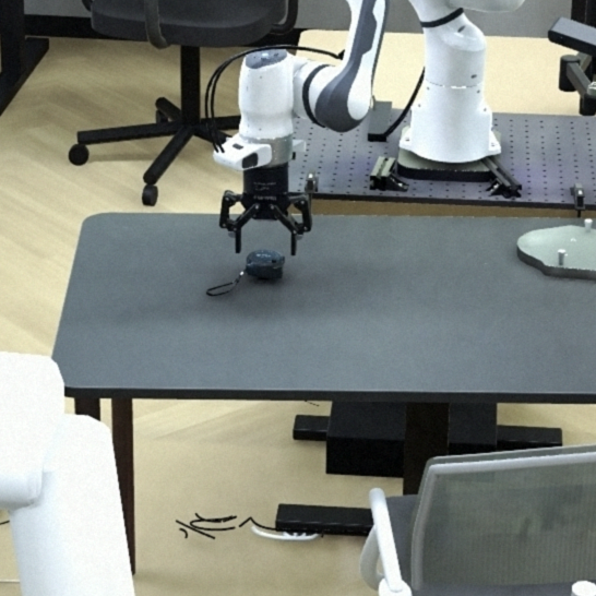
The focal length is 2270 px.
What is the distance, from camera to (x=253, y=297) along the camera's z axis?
12.191ft

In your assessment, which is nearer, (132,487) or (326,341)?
(326,341)

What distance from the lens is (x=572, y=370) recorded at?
11.431 feet

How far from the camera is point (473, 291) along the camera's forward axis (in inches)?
147.52

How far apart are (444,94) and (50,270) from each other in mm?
1765

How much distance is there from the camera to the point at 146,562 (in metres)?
4.359

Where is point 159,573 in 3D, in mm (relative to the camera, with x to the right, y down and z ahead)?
(-263, 525, 4323)

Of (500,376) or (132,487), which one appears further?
(132,487)

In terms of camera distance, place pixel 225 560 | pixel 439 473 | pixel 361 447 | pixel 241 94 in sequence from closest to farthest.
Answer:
pixel 439 473
pixel 241 94
pixel 225 560
pixel 361 447

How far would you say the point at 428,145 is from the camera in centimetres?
416.2

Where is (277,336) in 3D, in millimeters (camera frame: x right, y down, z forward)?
(-32, 61, 3581)

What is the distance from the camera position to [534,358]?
3521 millimetres

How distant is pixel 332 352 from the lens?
3533mm

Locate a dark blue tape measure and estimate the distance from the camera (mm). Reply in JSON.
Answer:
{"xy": [274, 263], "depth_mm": 3766}

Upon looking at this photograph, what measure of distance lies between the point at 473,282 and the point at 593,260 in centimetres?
21.3

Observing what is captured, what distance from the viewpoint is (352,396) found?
3.417 meters

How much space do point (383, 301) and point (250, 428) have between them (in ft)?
3.988

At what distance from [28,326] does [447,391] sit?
6.845 ft
